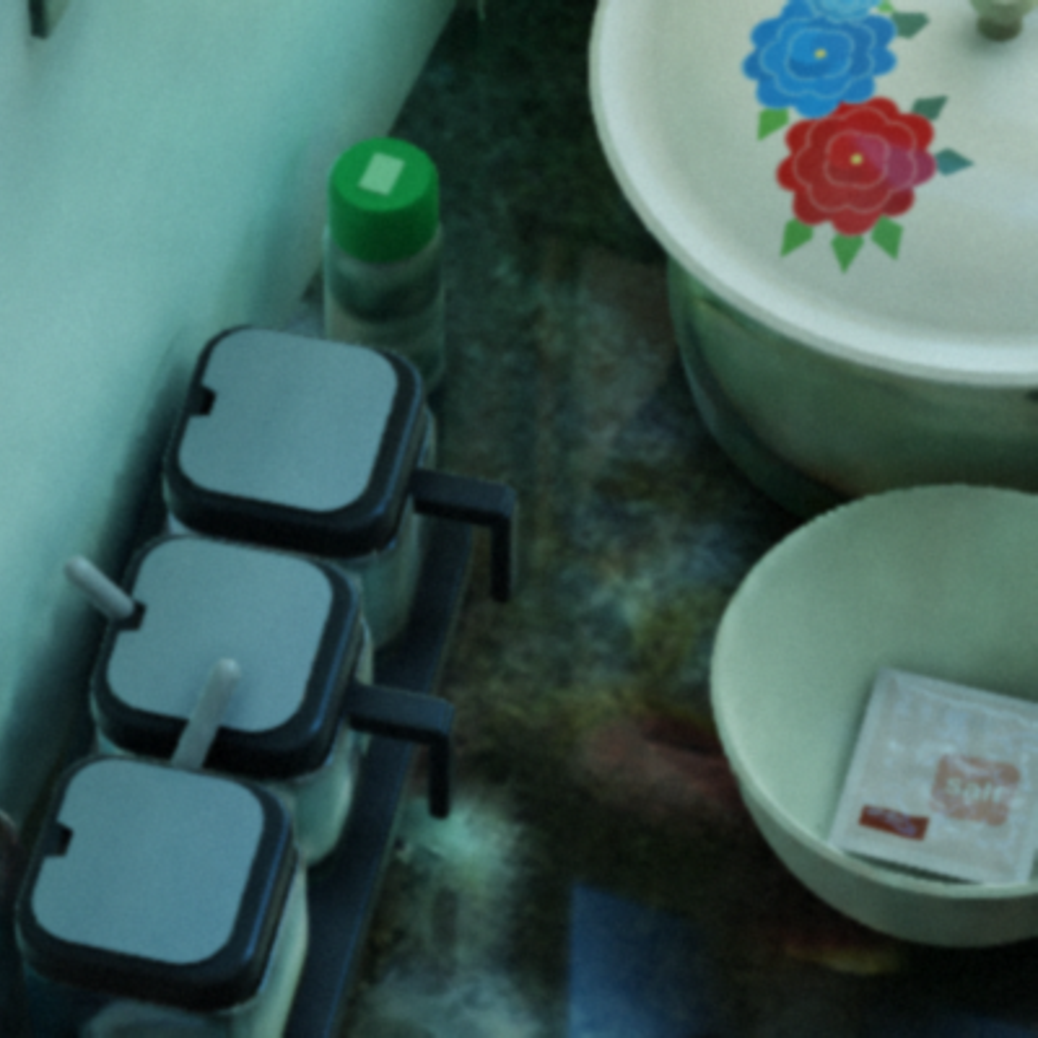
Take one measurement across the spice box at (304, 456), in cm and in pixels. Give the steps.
True size ~ 12.8 cm
Edges: (190, 379), (510, 595)
Size in pixels = sqrt((510 - 190)**2 + (595 - 379)**2) = 386 px
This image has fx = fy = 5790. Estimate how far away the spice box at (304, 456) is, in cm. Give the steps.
Depth = focal length * true size / size in pixels = 5790 * 12.8 / 386 = 192.0 cm
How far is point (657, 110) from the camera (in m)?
1.90
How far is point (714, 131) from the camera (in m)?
1.89
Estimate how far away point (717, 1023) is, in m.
1.85
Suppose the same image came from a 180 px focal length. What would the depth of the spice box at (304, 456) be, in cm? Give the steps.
Depth = focal length * true size / size in pixels = 180 * 12.8 / 386 = 6.0 cm
